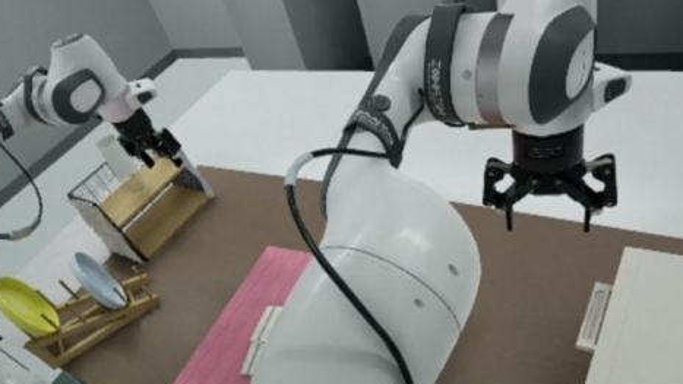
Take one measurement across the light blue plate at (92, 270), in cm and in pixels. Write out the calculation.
Physical span ≈ 16.9 cm
Edges: (72, 257), (121, 306)
Apparent span = sqrt((121 - 72)^2 + (306 - 257)^2) = 69 px
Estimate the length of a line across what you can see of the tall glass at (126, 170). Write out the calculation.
Physical span ≈ 18.6 cm
Edges: (103, 137), (141, 192)
Apparent span = sqrt((141 - 103)^2 + (192 - 137)^2) = 67 px
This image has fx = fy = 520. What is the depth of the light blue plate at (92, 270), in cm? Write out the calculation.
Distance = focal length * physical span / apparent span = 520 * 16.9 / 69 = 127.4 cm
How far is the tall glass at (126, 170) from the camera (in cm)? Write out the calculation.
Distance = focal length * physical span / apparent span = 520 * 18.6 / 67 = 144.4 cm
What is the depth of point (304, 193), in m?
1.552
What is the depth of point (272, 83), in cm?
213.7
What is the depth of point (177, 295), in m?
1.408
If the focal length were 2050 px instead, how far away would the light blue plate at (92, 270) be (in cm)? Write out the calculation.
Distance = focal length * physical span / apparent span = 2050 * 16.9 / 69 = 502.1 cm
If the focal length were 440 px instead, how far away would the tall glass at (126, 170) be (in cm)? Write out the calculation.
Distance = focal length * physical span / apparent span = 440 * 18.6 / 67 = 122.1 cm
